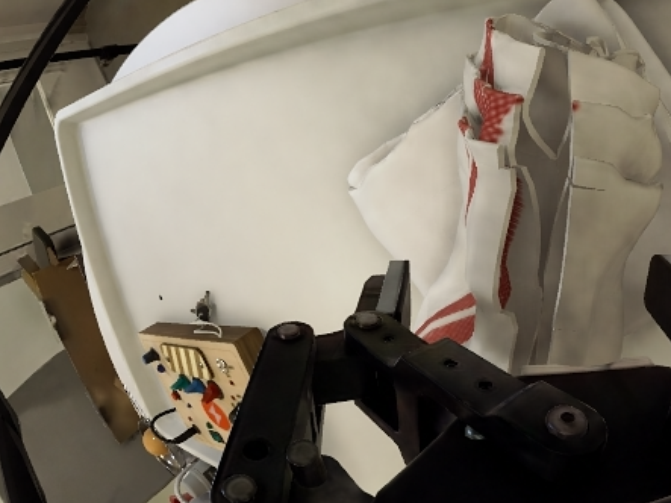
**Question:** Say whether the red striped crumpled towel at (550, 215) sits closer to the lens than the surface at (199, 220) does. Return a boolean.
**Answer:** true

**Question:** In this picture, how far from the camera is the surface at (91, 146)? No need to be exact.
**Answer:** around 48 cm

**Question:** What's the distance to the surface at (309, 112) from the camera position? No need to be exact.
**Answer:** around 27 cm

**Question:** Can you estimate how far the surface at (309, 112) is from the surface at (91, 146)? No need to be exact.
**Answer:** around 34 cm

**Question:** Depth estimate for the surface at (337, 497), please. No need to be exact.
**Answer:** around 7 cm

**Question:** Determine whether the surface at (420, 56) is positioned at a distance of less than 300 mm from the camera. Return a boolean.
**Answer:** true

